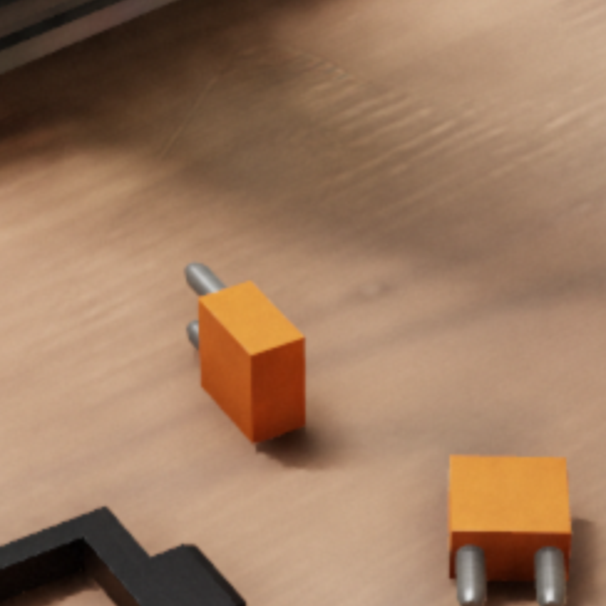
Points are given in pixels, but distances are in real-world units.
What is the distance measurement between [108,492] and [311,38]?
177 mm

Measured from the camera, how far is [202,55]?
644mm

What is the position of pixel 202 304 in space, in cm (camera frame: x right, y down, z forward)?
(-2.0, 0.0, 52.3)

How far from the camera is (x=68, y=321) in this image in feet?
1.82

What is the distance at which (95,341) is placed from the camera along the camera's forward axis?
1.807 feet

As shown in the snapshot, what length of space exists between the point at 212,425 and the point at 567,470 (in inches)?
2.78

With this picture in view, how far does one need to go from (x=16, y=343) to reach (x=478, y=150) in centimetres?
12.3

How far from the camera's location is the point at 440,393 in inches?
21.09

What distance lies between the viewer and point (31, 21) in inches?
25.26

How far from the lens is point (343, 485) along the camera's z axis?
1.681 feet

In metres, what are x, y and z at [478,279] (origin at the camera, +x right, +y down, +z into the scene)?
(0.037, -0.005, 0.568)

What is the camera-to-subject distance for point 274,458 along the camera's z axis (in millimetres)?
519

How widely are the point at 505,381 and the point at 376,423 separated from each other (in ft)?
0.10

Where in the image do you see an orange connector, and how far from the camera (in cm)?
(252, 353), 50.9 cm

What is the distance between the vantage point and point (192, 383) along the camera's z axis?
1.768 ft
